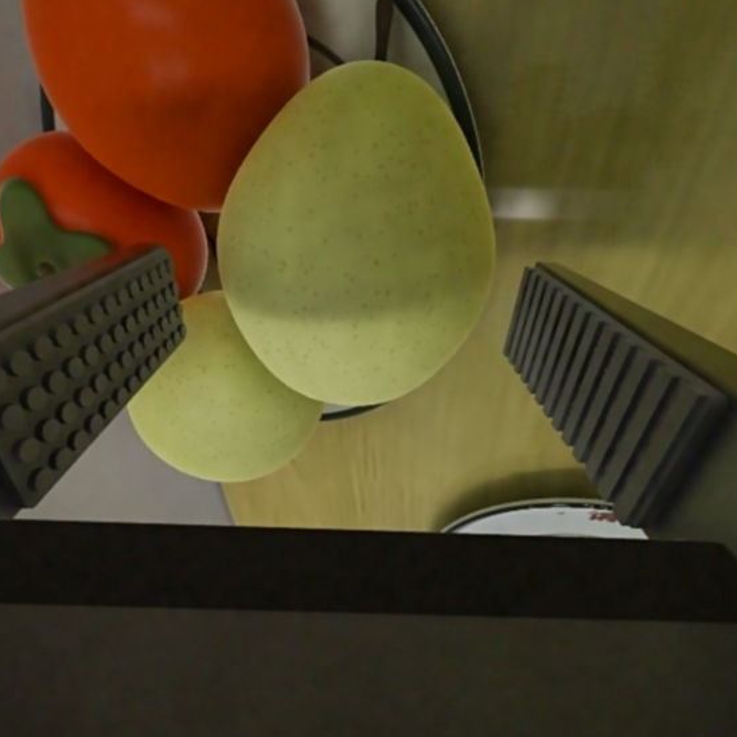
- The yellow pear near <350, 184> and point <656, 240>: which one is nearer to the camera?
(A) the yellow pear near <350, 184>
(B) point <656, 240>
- A
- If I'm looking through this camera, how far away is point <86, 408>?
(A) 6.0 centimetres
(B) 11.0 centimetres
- A
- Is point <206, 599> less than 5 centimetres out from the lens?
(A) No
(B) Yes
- B
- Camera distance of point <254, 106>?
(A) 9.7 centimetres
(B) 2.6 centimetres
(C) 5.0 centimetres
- A
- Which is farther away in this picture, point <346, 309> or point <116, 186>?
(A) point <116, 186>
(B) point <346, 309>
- A
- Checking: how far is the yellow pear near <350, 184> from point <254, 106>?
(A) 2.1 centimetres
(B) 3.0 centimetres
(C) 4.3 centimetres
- C
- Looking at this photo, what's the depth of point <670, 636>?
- 2.0 centimetres
